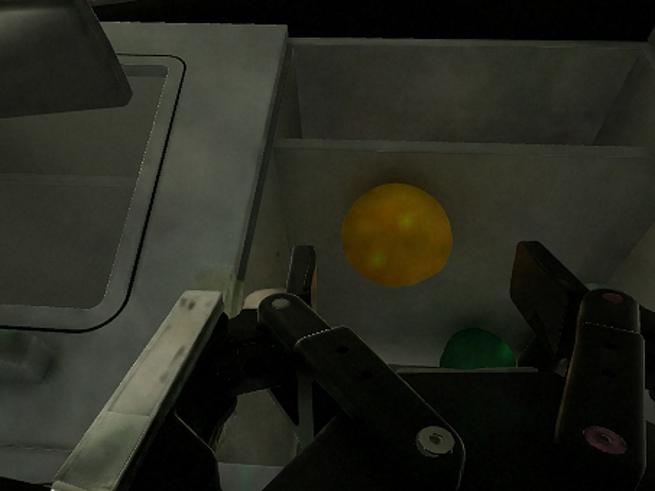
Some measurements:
### What depth does the camera see the surface at (610, 169) at? Tell me briefly.
About 28.1 cm.

### What's the straight distance from the yellow ball at (389, 233) over to the surface at (182, 394)? Tell me briefly.
I'd say 18.9 cm.

### How far back from the lens is the yellow ball at (389, 233)? Tell me briefly.
Depth: 26.8 cm.

### Work out how far the surface at (240, 273) is from the camera's viewpoint. Tell me briefly.
Its depth is about 22.7 cm.

### Estimate how far from the lens the surface at (527, 422) is. Tell me briefly.
Around 8.6 cm.

### Guess how far the surface at (182, 394) is from the lens. Tell me briefly.
9.3 cm from the camera.

### What's nearer the camera in this picture, the surface at (25, 64) or the surface at (203, 39)? Tell me briefly.
Should be the surface at (25, 64).

### How far is the surface at (203, 39) from the surface at (527, 422)? Tell me briefly.
I get 32.9 cm.

